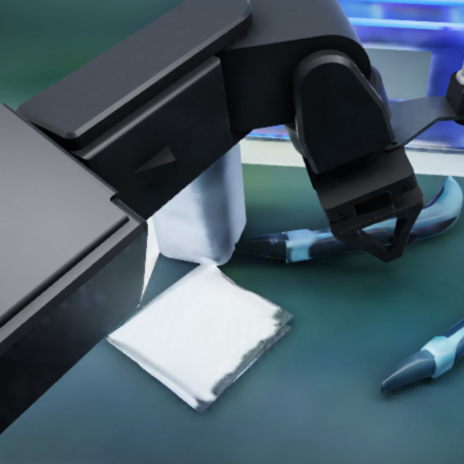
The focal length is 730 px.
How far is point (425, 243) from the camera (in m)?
0.597
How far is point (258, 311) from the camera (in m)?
0.539
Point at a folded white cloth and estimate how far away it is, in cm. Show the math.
Pixel: (193, 326)
Endpoints: (153, 376), (245, 289)
Span in the image = √((245 − 153)² + (376 − 289)²) = 127 px
Physical span ≈ 9.7 cm
Depth = focal length × physical span / span in the image = 730 × 9.7 / 127 = 55.8 cm
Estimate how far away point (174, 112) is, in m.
0.378
